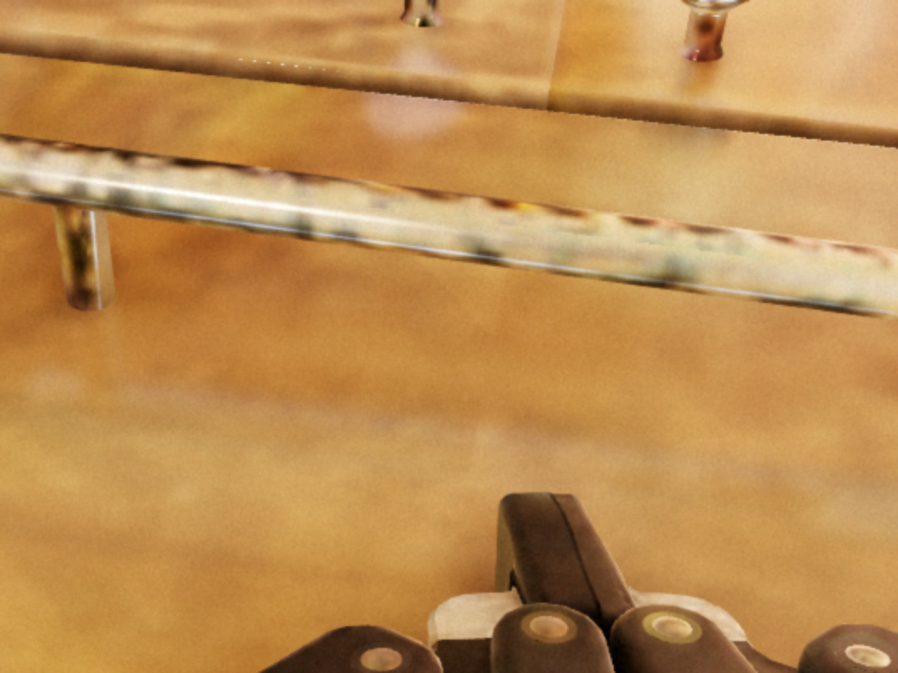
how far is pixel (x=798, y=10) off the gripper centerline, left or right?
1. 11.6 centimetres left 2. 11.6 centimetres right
2. 11.6 centimetres right

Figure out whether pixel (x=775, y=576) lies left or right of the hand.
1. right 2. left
1. right

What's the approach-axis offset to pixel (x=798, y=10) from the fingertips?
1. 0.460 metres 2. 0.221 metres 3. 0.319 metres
2. 0.221 metres

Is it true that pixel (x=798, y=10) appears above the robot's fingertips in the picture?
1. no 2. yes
2. yes

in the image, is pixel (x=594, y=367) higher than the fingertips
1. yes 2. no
1. yes

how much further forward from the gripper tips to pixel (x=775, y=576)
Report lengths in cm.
0.7 centimetres

